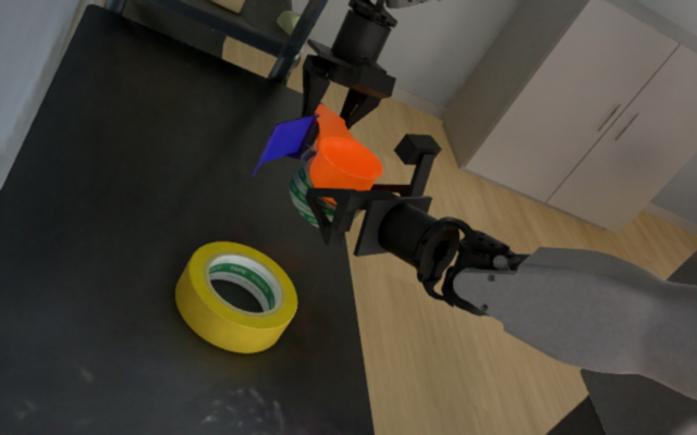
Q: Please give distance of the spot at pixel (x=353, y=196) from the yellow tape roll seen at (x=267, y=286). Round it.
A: about 5 inches
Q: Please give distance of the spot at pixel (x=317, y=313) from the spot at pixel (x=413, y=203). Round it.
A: about 6 inches
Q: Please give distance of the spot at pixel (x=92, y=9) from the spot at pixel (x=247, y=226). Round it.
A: about 18 inches
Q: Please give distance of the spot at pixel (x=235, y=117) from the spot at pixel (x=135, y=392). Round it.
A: about 20 inches
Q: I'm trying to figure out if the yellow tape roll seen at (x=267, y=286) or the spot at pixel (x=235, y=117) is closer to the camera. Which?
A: the yellow tape roll seen at (x=267, y=286)
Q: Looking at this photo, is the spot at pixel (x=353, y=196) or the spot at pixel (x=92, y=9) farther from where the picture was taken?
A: the spot at pixel (x=92, y=9)
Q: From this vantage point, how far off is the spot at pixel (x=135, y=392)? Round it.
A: about 24 inches
